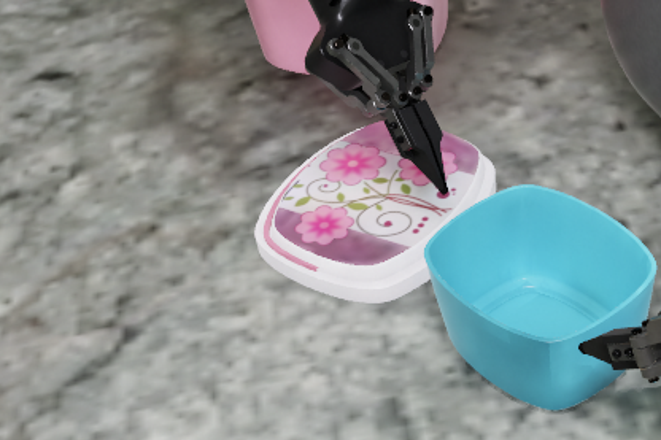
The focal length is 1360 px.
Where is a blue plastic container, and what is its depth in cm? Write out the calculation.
Location: (547, 291)
Opposite edges: (489, 379), (579, 200)
Span in pixels = sqrt((579 - 489)^2 + (379 - 200)^2) = 200 px
True span: about 13.0 cm
Distance = focal length * true span / span in pixels = 1360 * 13.0 / 200 = 88.4 cm
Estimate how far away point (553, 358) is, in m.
0.799
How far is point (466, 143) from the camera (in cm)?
100.5
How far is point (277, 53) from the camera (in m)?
1.128
